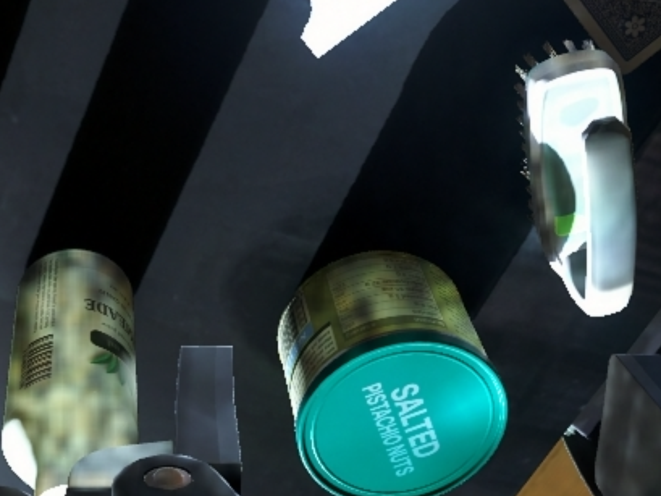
distance from camera to the teal lidded jar seen at (345, 299) (m)	0.478
depth order the white scrub brush seen at (597, 178) vs point (632, 349) - farther	point (632, 349)
distance from point (642, 490) to the teal lidded jar seen at (345, 299) (m)	0.324
point (62, 46) z-depth (m)	0.433
distance to point (236, 50) minus distance to point (642, 490) (m)	0.289
the white scrub brush seen at (597, 178) to point (325, 168) straight line (m)	0.112
estimated depth of point (230, 202) (m)	0.479
distance camera to point (370, 411) (m)	0.462
